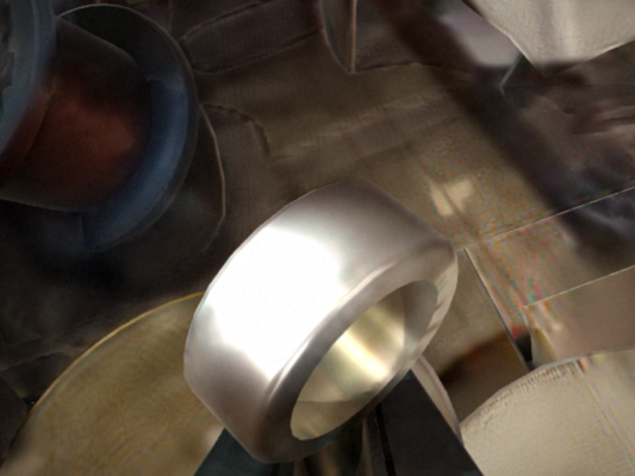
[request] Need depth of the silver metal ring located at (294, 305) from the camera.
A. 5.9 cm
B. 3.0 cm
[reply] A
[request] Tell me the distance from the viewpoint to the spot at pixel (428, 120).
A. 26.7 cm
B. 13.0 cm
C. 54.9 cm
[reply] C
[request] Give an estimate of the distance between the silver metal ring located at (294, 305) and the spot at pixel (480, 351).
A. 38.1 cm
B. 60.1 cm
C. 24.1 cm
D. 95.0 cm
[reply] A
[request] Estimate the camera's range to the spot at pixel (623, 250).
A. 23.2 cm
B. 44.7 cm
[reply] B
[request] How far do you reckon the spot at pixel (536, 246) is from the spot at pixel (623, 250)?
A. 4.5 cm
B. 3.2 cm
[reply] A
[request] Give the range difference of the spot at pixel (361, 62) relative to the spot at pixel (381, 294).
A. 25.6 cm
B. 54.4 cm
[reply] B
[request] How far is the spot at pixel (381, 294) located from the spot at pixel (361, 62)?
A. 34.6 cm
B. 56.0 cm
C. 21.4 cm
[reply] B
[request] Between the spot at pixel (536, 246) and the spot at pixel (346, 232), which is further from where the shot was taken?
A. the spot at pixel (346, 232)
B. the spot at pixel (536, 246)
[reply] B
